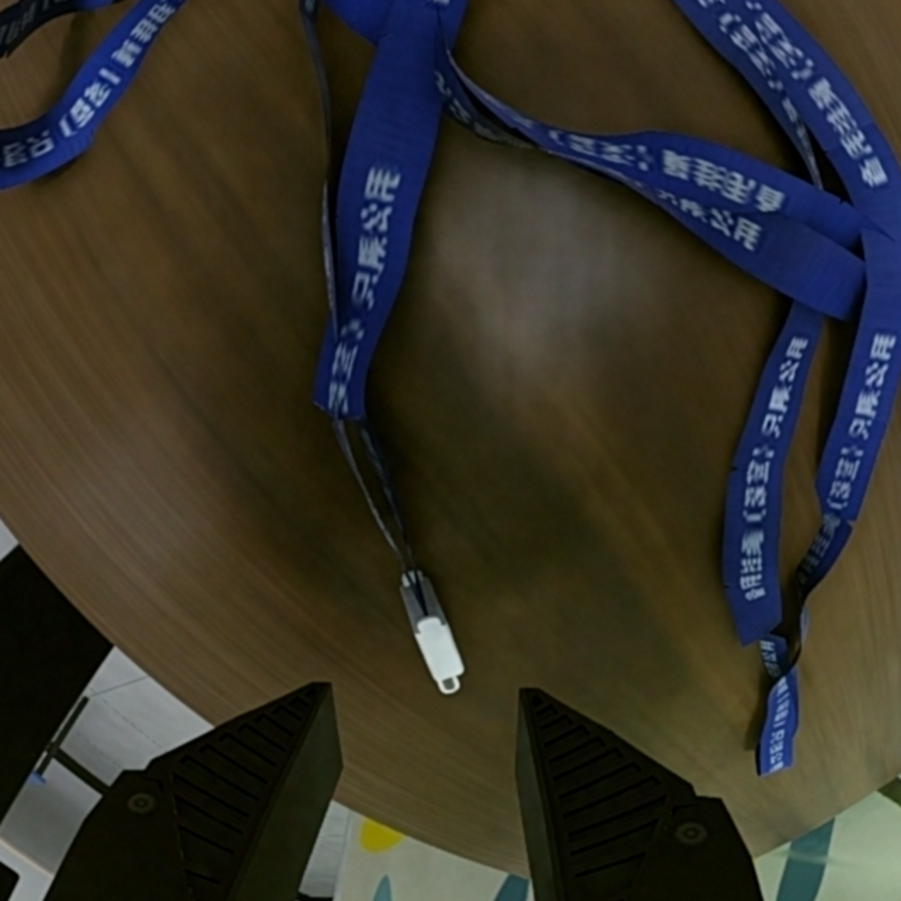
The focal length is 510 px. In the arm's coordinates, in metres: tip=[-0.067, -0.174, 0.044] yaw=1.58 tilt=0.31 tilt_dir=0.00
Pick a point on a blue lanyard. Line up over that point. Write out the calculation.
Blue lanyard: at (748, 212)
Where the gripper would land: (434, 630)
Error right in the image ≈ 0.083 m
Error up in the image ≈ 0.113 m
Image right, in the arm's axes = (cos(yaw), sin(yaw)) = (cos(1.58), sin(1.58)) = (-0.009, 1.000)
Image up, in the arm's axes = (-sin(yaw), cos(yaw)) = (-1.000, -0.009)
Move = error right * image right + error up * image up = 0.083 * (-0.009, 1.000) + 0.113 * (-1.000, -0.009) = (-0.114, 0.082) m
Target = tip + move = (-0.067, -0.174) + (-0.114, 0.082) = (-0.181, -0.092) m
Length of the move = sqrt((-0.114)^2 + 0.082^2) = 0.140 m
Lined up to begin with (within 0.02 m)? 0.140 >= 0.02, so no
